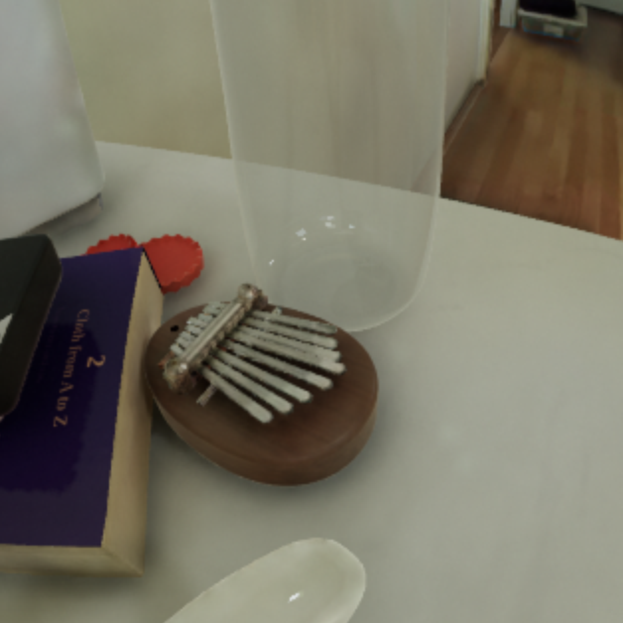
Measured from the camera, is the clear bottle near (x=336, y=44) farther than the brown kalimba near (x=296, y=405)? no
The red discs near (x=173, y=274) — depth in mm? 197 mm
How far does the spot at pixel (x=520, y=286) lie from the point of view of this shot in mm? 191 mm
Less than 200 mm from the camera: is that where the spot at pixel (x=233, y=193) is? no
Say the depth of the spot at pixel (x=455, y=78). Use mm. 1515 mm
